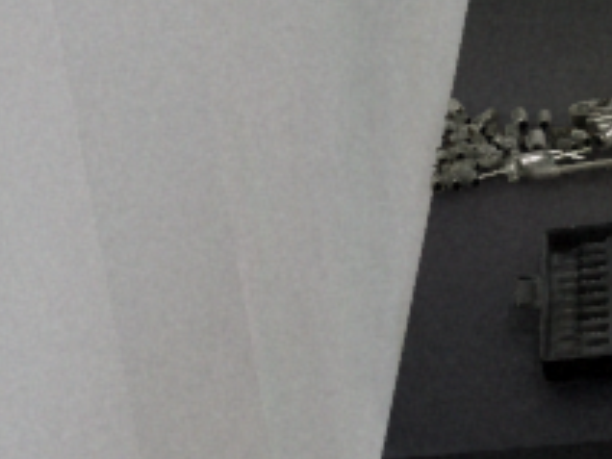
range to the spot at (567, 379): 2.51 m
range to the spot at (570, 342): 2.56 m
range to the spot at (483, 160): 2.89 m
